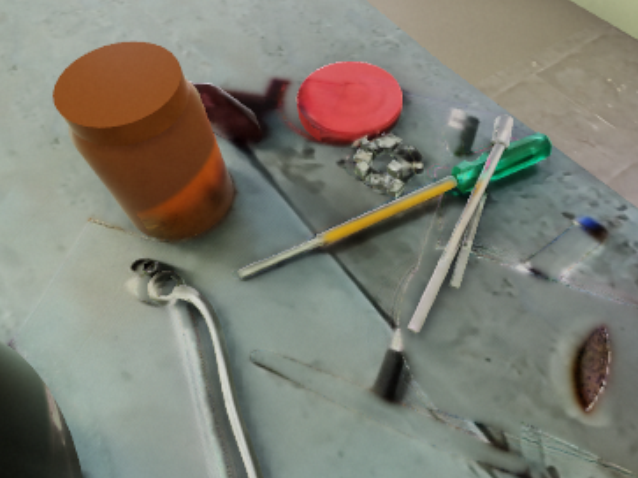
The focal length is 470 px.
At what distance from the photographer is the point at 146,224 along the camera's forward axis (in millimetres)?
396

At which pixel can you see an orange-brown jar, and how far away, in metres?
[157, 123], 0.320 metres

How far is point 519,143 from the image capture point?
412 mm

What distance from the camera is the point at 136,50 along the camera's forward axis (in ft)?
1.139

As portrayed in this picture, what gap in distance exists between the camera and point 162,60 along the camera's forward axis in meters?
0.339

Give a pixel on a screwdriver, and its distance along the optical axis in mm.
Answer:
(463, 181), 403 mm

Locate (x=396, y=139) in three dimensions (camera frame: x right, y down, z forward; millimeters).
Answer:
(78, -95, 449)

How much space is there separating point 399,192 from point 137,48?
0.232 metres

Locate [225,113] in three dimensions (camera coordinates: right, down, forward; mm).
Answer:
(-86, -122, 469)

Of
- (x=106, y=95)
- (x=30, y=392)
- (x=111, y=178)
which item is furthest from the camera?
(x=111, y=178)

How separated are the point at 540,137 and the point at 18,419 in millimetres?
430

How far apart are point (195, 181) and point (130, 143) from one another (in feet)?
0.196

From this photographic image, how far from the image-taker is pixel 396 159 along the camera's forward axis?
44.3 cm

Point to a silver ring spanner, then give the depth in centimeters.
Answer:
[229, 394], 32.1 centimeters

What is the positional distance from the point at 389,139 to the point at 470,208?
0.115m

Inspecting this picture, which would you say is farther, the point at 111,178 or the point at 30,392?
the point at 111,178

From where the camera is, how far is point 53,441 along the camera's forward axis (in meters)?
0.272

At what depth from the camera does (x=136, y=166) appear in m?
0.333

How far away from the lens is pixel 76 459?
0.285m

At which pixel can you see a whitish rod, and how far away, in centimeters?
(503, 125), 40.0 centimeters

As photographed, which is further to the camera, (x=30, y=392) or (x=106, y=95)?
(x=106, y=95)
